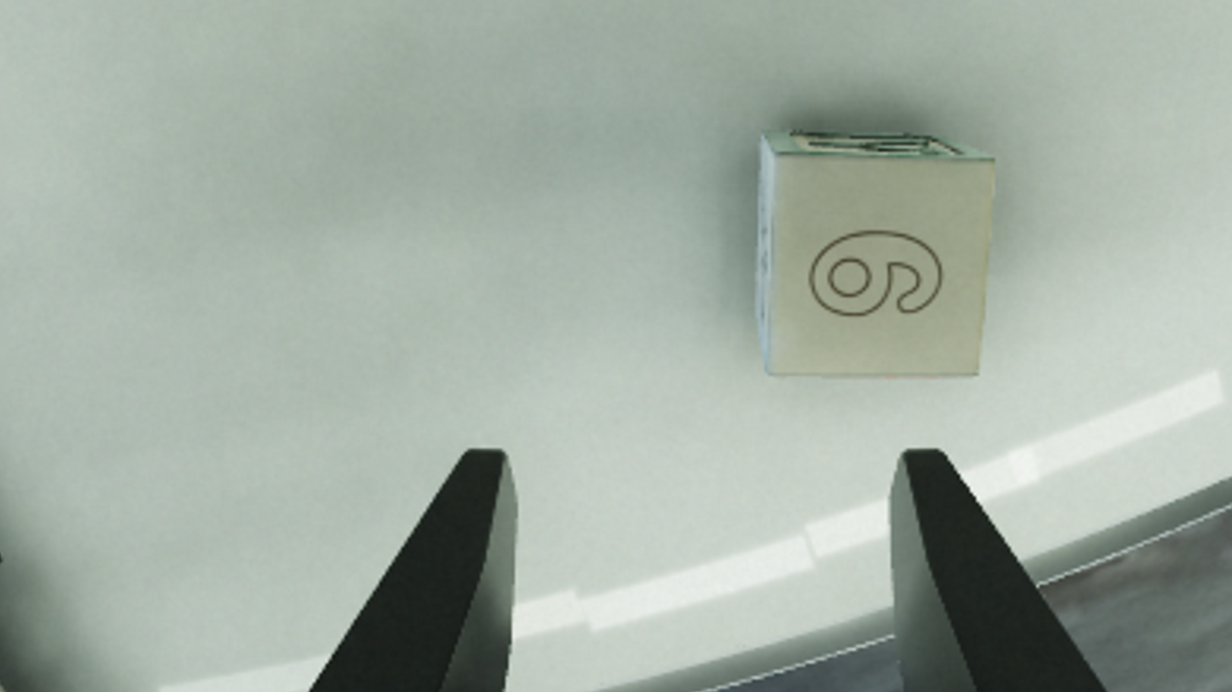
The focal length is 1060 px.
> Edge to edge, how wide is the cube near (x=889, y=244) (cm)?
3.2
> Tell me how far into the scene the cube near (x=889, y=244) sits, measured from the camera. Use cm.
13.7
